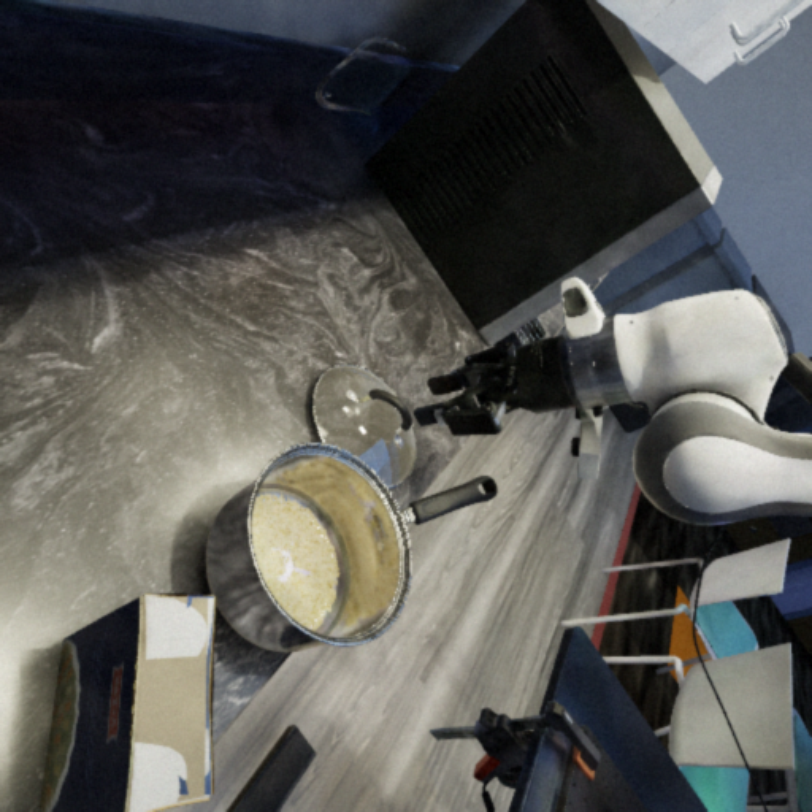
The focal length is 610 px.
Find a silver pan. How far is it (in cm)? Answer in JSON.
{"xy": [370, 586], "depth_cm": 58.6}
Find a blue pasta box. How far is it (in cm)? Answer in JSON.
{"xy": [141, 658], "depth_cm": 34.2}
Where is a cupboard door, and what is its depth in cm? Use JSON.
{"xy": [679, 18], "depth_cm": 64.1}
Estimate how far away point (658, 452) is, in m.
0.486
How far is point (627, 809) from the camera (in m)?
0.799
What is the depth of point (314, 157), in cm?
95.4
